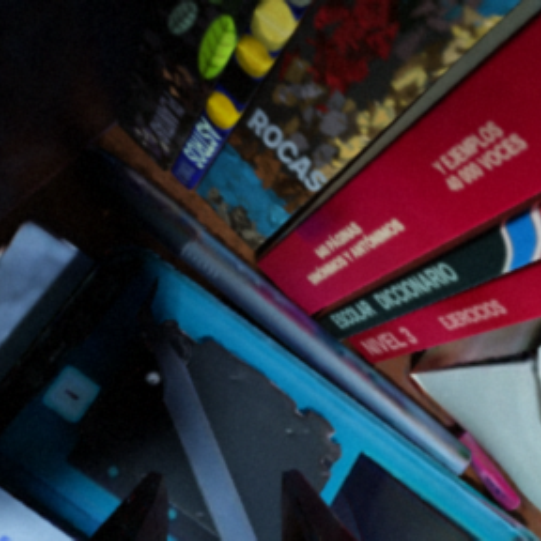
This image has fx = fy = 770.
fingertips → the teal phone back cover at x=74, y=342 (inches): 3
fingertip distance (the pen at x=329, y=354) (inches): 4
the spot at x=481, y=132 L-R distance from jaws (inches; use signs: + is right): 2
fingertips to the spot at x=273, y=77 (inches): 3
